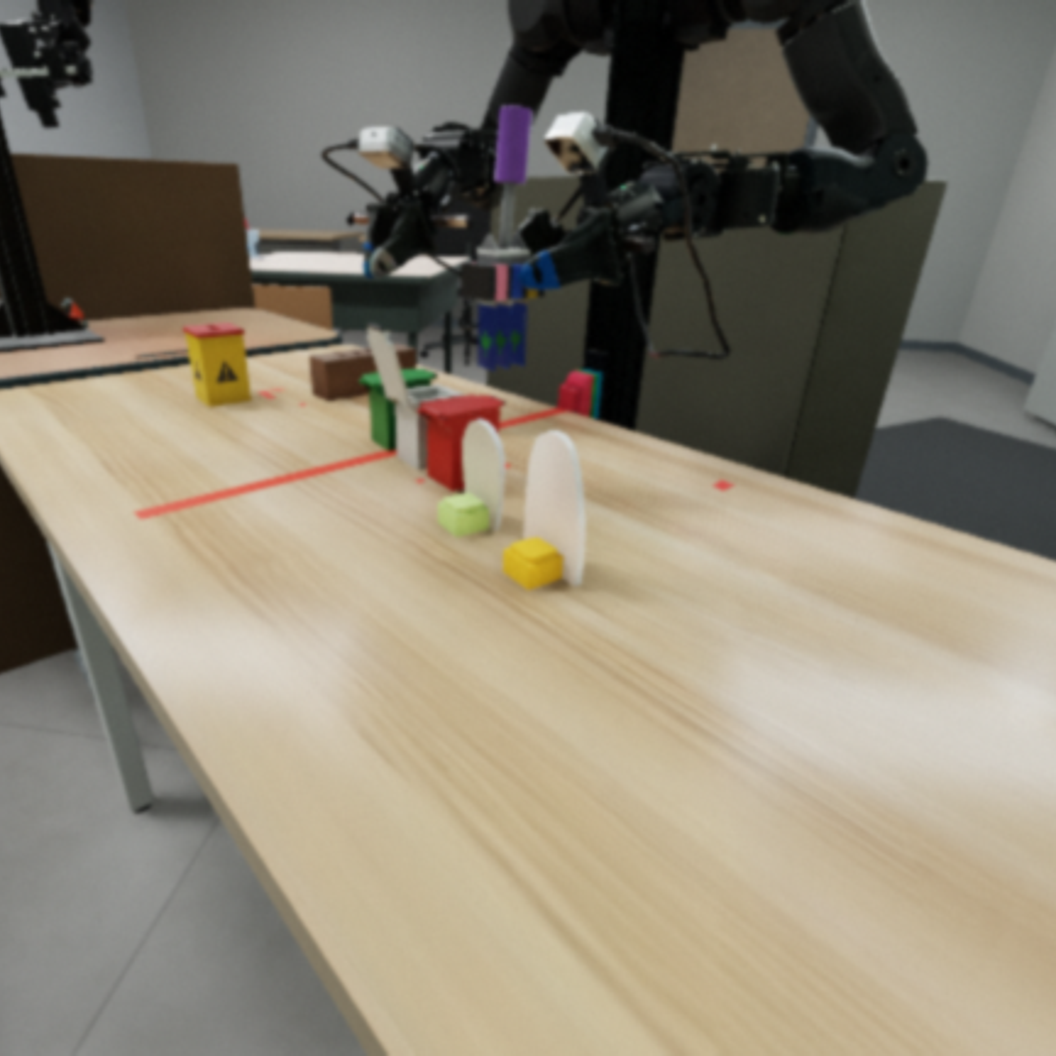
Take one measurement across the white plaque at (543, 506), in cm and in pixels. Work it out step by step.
Real span: about 10.8 cm
Opposite edges: (543, 433), (543, 584)
Span in the image = 584 - 433 = 151 px
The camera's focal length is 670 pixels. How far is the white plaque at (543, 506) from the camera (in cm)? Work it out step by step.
Depth = focal length * real span / span in the image = 670 * 10.8 / 151 = 47.9 cm
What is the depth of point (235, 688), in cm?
38.1
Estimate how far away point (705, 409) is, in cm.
140.8
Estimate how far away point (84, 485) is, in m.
0.637
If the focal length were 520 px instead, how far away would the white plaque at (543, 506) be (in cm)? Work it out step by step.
Depth = focal length * real span / span in the image = 520 * 10.8 / 151 = 37.2 cm
